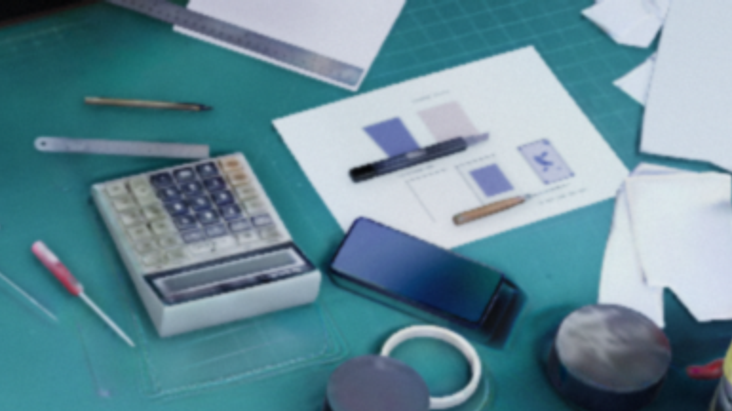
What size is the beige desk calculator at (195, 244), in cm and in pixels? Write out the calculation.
Real span ≈ 15.9 cm
Edges: (123, 262), (282, 224)
Span in pixels = √((282 − 123)² + (262 − 224)²) = 163 px
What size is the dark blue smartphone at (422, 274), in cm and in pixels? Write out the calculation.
Real span ≈ 15.4 cm
Edges: (340, 241), (492, 302)
Span in pixels = √((492 − 340)² + (302 − 241)²) = 164 px
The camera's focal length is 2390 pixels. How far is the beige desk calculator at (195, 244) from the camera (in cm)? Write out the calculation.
Distance = focal length × real span ÷ span in pixels = 2390 × 15.9 ÷ 163 = 233.1 cm
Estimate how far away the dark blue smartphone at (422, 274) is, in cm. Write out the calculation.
Distance = focal length × real span ÷ span in pixels = 2390 × 15.4 ÷ 164 = 224.4 cm
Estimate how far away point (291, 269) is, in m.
2.214
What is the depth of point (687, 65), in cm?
244.3
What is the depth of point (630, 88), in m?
2.428
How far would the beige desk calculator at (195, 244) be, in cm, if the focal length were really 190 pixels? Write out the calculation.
Distance = focal length × real span ÷ span in pixels = 190 × 15.9 ÷ 163 = 18.5 cm
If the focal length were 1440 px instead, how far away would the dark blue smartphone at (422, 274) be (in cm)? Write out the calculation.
Distance = focal length × real span ÷ span in pixels = 1440 × 15.4 ÷ 164 = 135.2 cm
